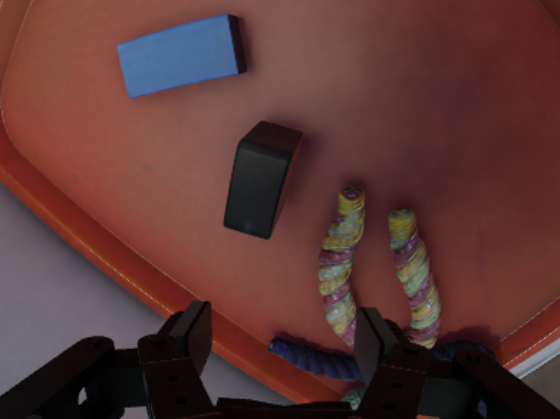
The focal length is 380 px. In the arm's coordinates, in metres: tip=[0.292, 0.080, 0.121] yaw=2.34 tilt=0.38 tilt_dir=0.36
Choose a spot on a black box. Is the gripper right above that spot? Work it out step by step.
Black box: at (266, 178)
Spot straight below the gripper: (307, 237)
Offset right in the picture ≈ -0.015 m
Offset up in the picture ≈ 0.051 m
Picture right, in the arm's axes = (cos(yaw), sin(yaw)) = (cos(2.34), sin(2.34)) = (-0.696, 0.718)
Picture up, in the arm's axes = (-sin(yaw), cos(yaw)) = (-0.718, -0.696)
Move = offset right × picture right + offset up × picture up = -0.015 × (-0.696, 0.718) + 0.051 × (-0.718, -0.696) = (-0.026, -0.046) m
Target = tip + move = (0.292, 0.080) + (-0.026, -0.046) = (0.266, 0.034) m
Length of the move = √((-0.026)² + (-0.046)²) = 0.053 m
Lined up (within 0.02 m)? 0.053 ≥ 0.02, so no
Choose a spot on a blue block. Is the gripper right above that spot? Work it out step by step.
Blue block: at (204, 40)
Spot straight below the gripper: (307, 237)
Offset right in the picture ≈ -0.052 m
Offset up in the picture ≈ 0.105 m
Picture right, in the arm's axes = (cos(yaw), sin(yaw)) = (cos(2.34), sin(2.34)) = (-0.696, 0.718)
Picture up, in the arm's axes = (-sin(yaw), cos(yaw)) = (-0.718, -0.696)
Move = offset right × picture right + offset up × picture up = -0.052 × (-0.696, 0.718) + 0.105 × (-0.718, -0.696) = (-0.039, -0.110) m
Target = tip + move = (0.292, 0.080) + (-0.039, -0.110) = (0.253, -0.030) m
Length of the move = √((-0.039)² + (-0.110)²) = 0.117 m
Lined up (within 0.02 m)? 0.117 ≥ 0.02, so no
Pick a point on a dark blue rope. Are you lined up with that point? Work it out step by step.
Dark blue rope: at (328, 362)
Spot straight below the gripper: (307, 237)
Offset right in the picture ≈ 0.021 m
Offset up in the picture ≈ -0.086 m
Picture right, in the arm's axes = (cos(yaw), sin(yaw)) = (cos(2.34), sin(2.34)) = (-0.696, 0.718)
Picture up, in the arm's axes = (-sin(yaw), cos(yaw)) = (-0.718, -0.696)
Move = offset right × picture right + offset up × picture up = 0.021 × (-0.696, 0.718) + (-0.086) × (-0.718, -0.696) = (0.047, 0.075) m
Target = tip + move = (0.292, 0.080) + (0.047, 0.075) = (0.339, 0.155) m
Length of the move = √(0.047² + 0.075²) = 0.089 m
Lined up (within 0.02 m)? 0.089 ≥ 0.02, so no
